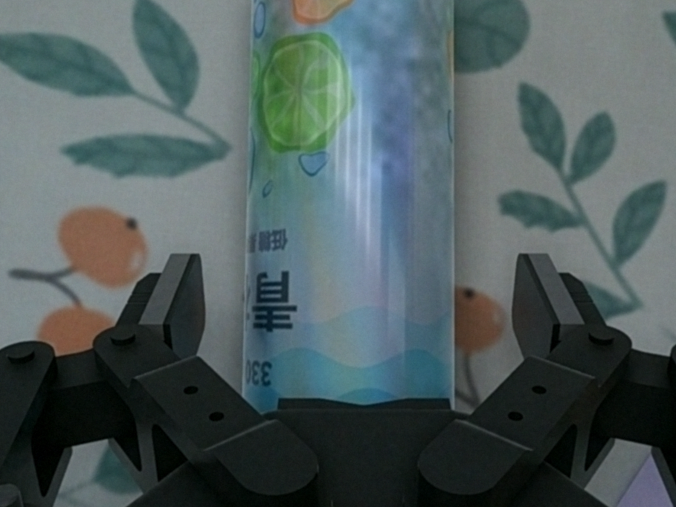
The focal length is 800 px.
Q1. Pixel column 428, row 499 vs pixel column 335, row 250: is the first one nearer the camera? Reply YES or NO.
A1. YES

Q2. what is distance of the blue drink can at column 336, row 329 to the camera
(in centimeters) Reply in plain English.
A2. The range from the camera to the blue drink can at column 336, row 329 is 18.7 centimetres.

Q3. Could you estimate how far pixel column 400, row 173 is from the camera? (in centimeters) Reply in plain English.
A3. The camera sees pixel column 400, row 173 at a depth of 19.3 centimetres.

Q4. If I'm looking through this camera, how far away is pixel column 352, row 29? (in centimeters) Reply in plain English.
A4. As far as I can tell, pixel column 352, row 29 is 19.3 centimetres from the camera.

Q5. quick check: pixel column 48, row 85 or pixel column 657, row 366 closer to cam? Reply in plain English.
A5. When pixel column 48, row 85 and pixel column 657, row 366 are compared by distance to the camera, the closer is pixel column 657, row 366.

